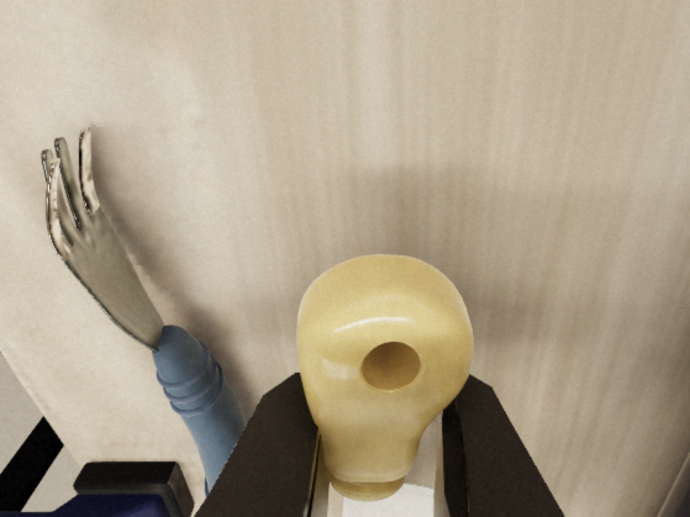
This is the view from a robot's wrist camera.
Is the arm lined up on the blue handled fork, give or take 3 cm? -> no
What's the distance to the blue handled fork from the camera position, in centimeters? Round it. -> Maybe 11 cm.
